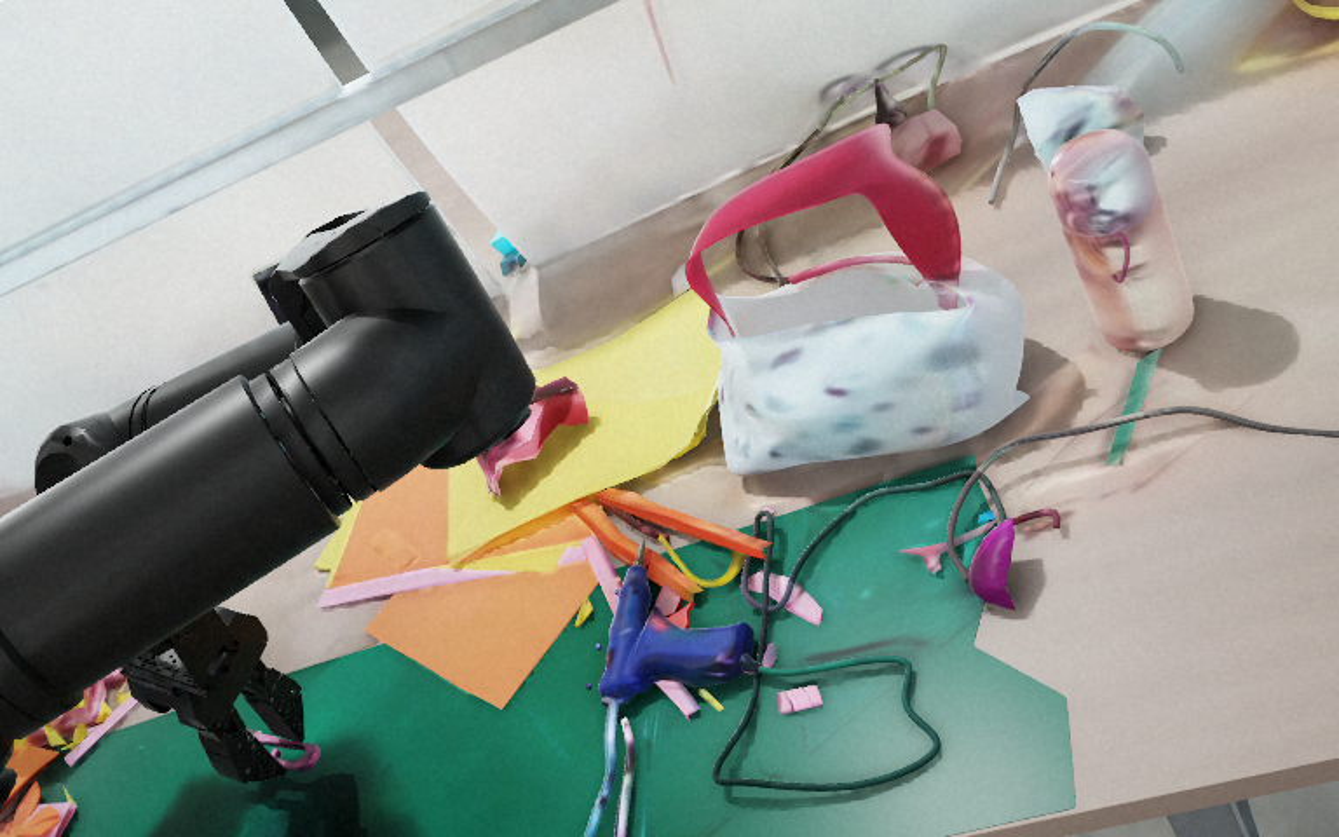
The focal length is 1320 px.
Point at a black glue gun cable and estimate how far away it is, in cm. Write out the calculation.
Location: (715, 778)
Endpoints: (734, 735), (920, 717)
Apparent span = sqrt((920 - 734)^2 + (735 - 717)^2) = 187 px
Physical span: about 12.9 cm
Distance from the camera = focal length * physical span / apparent span = 1320 * 12.9 / 187 = 91.1 cm
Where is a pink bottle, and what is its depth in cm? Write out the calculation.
Location: (1153, 258)
Endpoints: (1086, 295), (1182, 262)
Apparent span = sqrt((1182 - 1086)^2 + (295 - 262)^2) = 102 px
Physical span: about 6.7 cm
Distance from the camera = focal length * physical span / apparent span = 1320 * 6.7 / 102 = 86.7 cm
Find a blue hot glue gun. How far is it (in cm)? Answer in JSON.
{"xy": [625, 677], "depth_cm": 95.5}
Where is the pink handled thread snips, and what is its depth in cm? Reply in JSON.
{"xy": [309, 757], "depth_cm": 102.6}
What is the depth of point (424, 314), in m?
0.62
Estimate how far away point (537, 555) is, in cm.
111.8
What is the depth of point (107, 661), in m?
0.58
